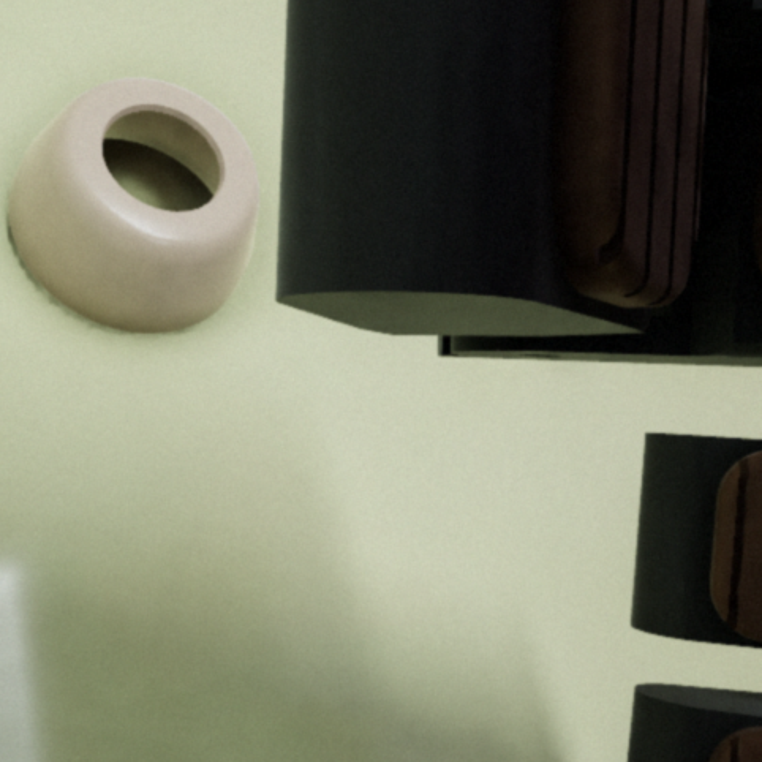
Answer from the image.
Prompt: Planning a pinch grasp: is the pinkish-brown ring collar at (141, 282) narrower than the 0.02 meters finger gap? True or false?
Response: false

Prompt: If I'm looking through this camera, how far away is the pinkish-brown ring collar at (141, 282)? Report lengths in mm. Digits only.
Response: 160

